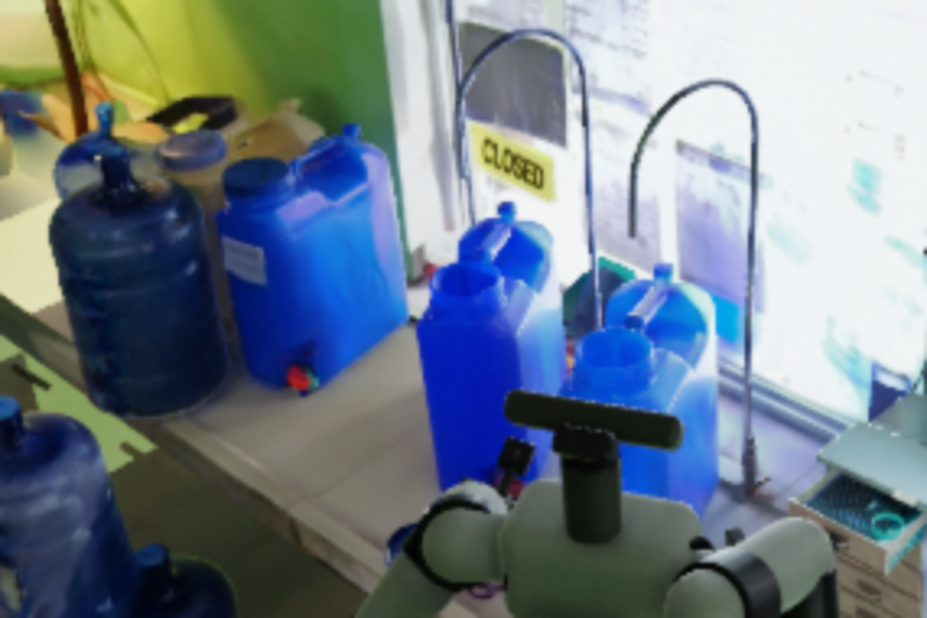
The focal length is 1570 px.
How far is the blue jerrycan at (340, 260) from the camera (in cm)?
302.5
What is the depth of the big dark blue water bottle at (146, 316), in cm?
281.1
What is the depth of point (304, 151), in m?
3.000
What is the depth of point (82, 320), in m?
2.739
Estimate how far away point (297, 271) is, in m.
2.756
